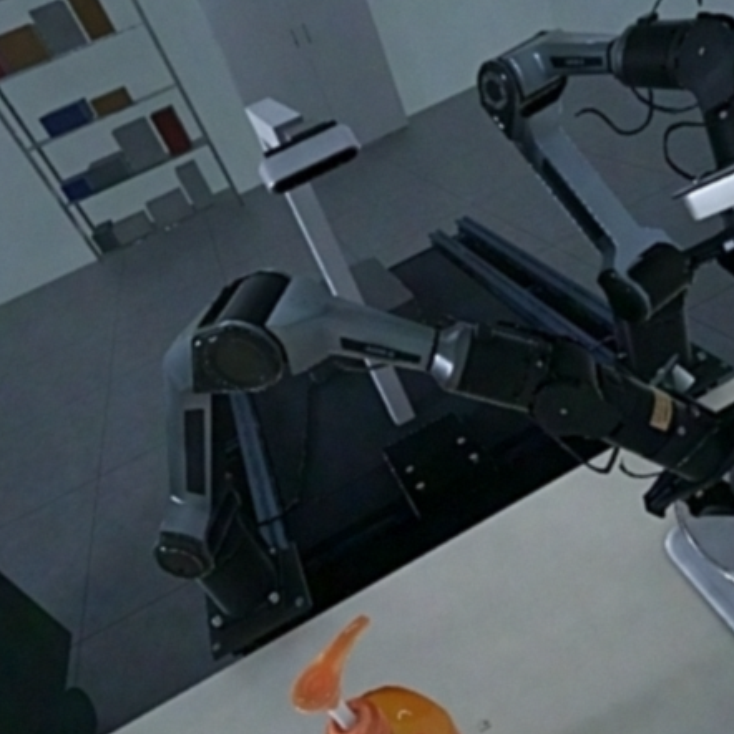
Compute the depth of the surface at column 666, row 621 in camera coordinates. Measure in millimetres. 581 millimeters
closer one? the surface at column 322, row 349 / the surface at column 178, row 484 the surface at column 322, row 349
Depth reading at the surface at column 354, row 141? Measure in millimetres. 575 millimeters
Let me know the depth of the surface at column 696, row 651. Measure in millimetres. 548 millimeters
